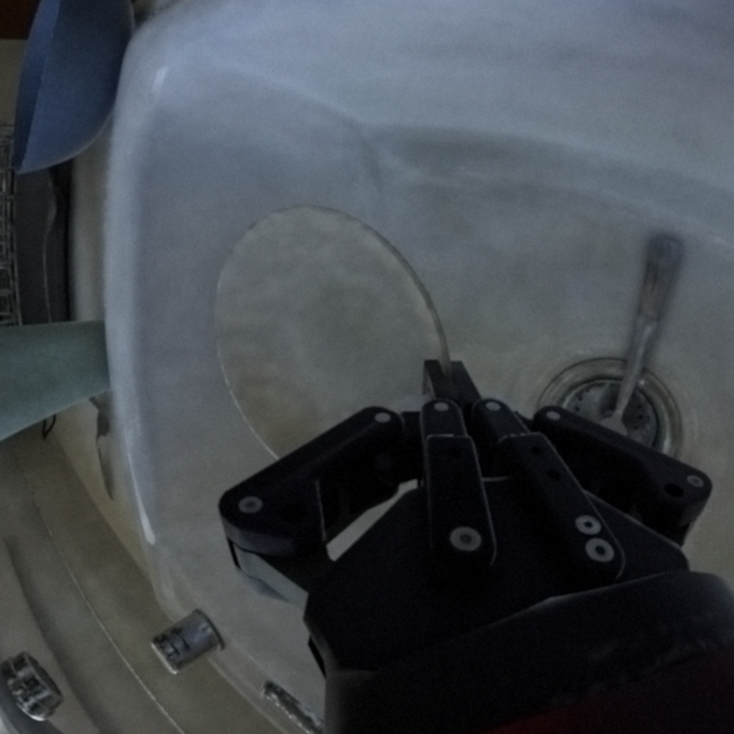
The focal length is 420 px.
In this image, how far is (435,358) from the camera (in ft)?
0.558

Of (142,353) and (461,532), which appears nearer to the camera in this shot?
(461,532)

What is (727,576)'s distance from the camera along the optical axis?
0.690 ft

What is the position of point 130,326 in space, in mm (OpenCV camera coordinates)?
(-156, -27, 249)

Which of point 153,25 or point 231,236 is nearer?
point 153,25

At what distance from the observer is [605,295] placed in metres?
0.248

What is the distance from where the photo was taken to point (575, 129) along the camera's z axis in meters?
0.177

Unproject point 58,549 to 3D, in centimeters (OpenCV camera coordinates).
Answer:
(-44.4, 25.9, 45.4)

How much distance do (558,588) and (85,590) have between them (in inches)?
23.06

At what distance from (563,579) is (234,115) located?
0.285m

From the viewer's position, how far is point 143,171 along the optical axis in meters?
0.212

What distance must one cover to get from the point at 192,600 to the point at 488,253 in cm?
38.1

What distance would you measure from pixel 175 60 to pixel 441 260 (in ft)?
0.755

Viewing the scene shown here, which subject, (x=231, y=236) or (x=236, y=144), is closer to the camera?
(x=236, y=144)

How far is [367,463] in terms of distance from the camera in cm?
12.0

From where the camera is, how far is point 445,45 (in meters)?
0.127

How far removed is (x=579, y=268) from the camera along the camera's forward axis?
0.254 m

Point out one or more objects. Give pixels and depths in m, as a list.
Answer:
- faucet spout (25, 677): 0.080 m
- cup (69, 361): 0.254 m
- blue dish (84, 42): 0.159 m
